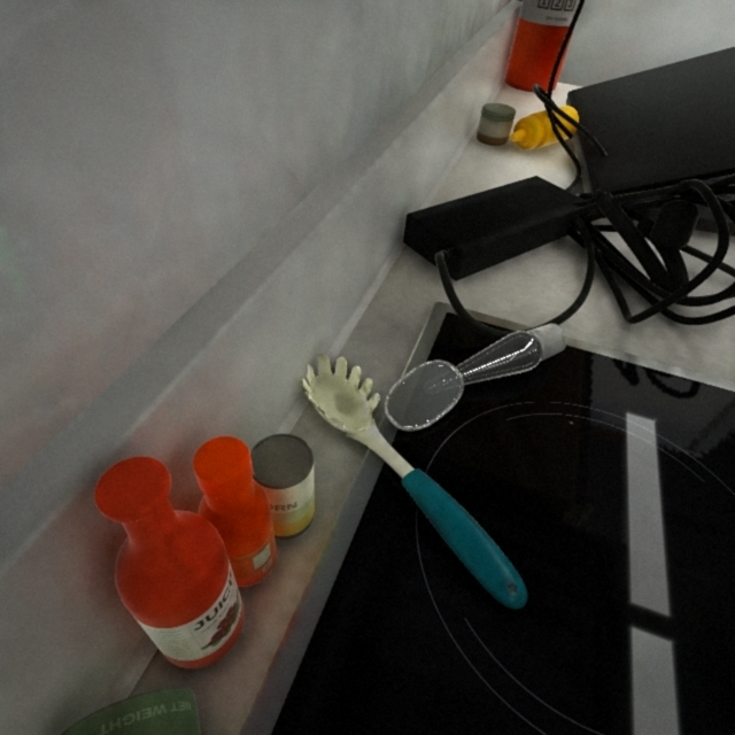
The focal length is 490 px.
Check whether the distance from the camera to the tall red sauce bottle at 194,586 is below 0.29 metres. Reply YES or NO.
YES
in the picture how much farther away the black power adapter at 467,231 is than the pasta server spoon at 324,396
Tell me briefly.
0.099 metres, approximately.
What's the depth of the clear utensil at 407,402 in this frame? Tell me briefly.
The camera is 0.273 metres from the clear utensil at 407,402.
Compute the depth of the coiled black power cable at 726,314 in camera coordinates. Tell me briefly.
That's 0.337 metres.
